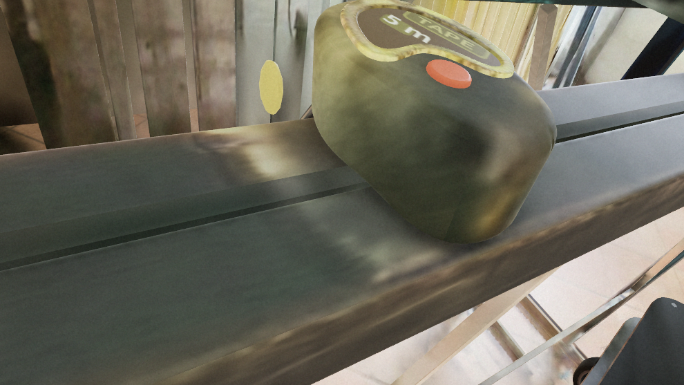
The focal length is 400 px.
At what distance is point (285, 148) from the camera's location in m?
0.115

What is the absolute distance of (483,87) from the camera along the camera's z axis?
93 millimetres

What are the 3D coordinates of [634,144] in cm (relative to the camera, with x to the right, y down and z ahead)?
(11.9, -2.0, 16.3)

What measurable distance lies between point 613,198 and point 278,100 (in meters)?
0.110

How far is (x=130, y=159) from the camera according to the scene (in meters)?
0.099

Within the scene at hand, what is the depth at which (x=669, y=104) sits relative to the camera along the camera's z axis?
20.5 cm

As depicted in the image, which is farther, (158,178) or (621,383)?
(621,383)

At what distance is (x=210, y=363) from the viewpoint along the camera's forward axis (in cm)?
6.7

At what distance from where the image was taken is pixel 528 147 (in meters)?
0.080

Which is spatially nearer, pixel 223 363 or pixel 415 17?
pixel 223 363

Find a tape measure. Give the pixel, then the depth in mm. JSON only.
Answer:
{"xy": [466, 129], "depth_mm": 78}

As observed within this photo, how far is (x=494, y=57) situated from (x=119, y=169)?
99mm

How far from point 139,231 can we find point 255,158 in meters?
0.037

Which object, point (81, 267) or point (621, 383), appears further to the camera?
point (621, 383)

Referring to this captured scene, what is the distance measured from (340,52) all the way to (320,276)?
5.1 centimetres

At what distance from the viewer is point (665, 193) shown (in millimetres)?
154

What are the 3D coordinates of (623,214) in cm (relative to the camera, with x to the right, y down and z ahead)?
(10.0, 0.8, 14.3)

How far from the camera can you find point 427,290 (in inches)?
3.72
